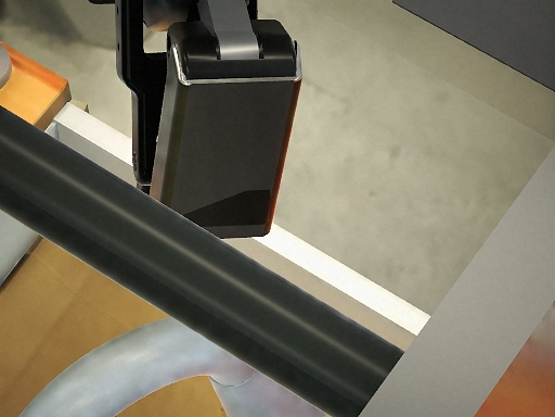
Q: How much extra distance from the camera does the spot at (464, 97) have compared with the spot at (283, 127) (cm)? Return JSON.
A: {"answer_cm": 110}
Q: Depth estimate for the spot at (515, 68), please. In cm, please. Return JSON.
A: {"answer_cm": 160}
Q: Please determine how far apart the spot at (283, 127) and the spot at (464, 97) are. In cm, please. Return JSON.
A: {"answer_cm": 111}
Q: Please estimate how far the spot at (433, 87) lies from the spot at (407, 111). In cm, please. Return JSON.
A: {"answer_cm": 3}
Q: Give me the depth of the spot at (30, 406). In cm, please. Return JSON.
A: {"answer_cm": 63}
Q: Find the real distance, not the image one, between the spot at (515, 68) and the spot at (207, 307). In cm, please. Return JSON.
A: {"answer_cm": 129}
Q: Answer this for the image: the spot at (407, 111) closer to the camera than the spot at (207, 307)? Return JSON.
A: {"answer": false}
